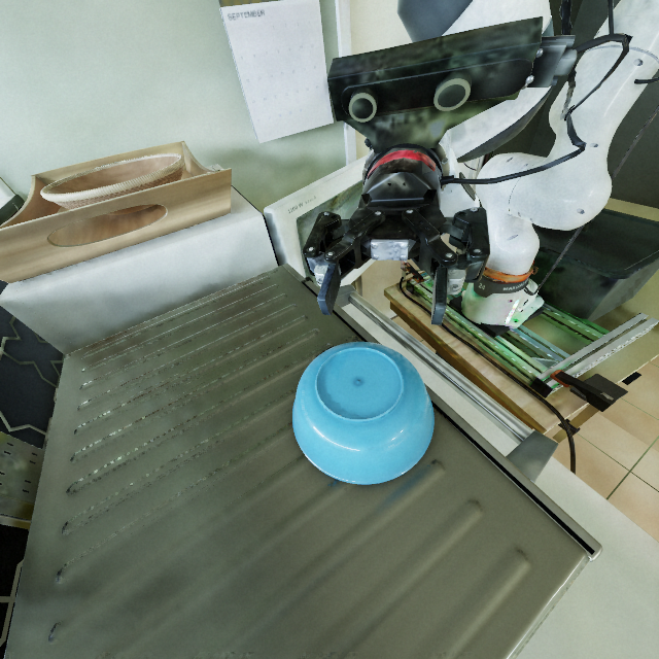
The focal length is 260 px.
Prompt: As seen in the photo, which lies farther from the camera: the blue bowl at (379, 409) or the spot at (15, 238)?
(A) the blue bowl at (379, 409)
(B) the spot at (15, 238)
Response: B

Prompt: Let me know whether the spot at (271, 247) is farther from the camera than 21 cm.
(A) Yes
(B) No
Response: A

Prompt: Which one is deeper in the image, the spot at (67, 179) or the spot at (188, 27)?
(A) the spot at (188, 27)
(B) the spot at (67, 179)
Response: A

